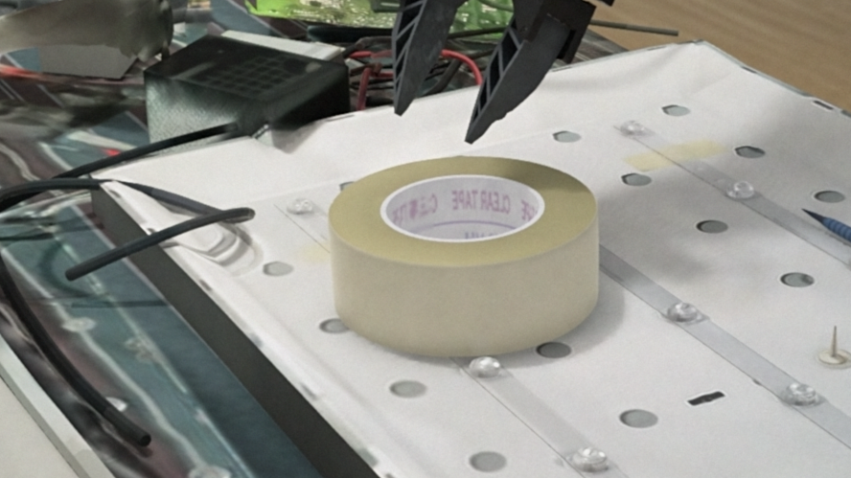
Q1. I want to know how far the pale yellow tape roll is from the camera. In mm, please.
A1. 883 millimetres.

Q2. Can you estimate how wide the pale yellow tape roll actually is (mm)?
A2. 130 millimetres.

